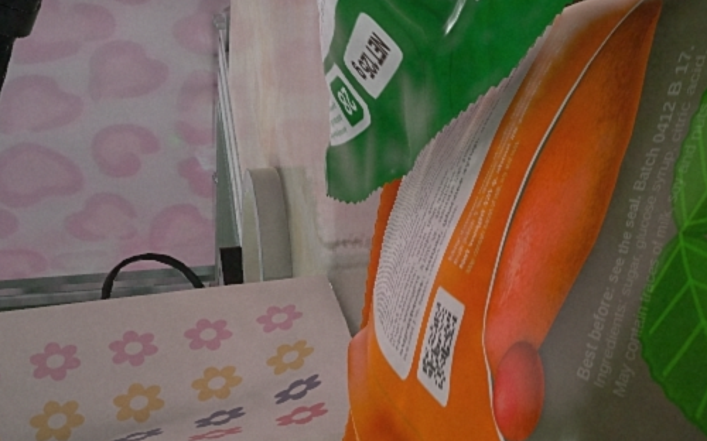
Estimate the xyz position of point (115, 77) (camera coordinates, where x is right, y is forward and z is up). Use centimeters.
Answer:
(-18.2, 83.0, 11.1)

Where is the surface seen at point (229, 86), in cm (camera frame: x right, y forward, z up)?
(-8.3, 72.5, 9.2)

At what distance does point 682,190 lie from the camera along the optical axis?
9.0 cm

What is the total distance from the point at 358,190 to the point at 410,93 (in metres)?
0.037

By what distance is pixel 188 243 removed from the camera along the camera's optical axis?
3.204ft

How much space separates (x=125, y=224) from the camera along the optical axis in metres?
0.945

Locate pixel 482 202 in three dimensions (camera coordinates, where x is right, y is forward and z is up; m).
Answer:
(0.016, 0.131, 0.002)

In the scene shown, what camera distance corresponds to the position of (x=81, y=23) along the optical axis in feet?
2.592

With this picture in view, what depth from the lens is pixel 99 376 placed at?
1.140ft

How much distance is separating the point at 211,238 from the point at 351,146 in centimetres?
80.6

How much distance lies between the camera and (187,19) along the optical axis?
79.9cm

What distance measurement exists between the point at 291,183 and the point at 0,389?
159 mm

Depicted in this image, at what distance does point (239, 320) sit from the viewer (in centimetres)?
36.4

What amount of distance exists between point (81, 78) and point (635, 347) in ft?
2.557

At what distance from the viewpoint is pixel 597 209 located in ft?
0.337

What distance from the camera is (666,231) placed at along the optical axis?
90mm

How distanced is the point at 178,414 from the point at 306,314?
54 mm
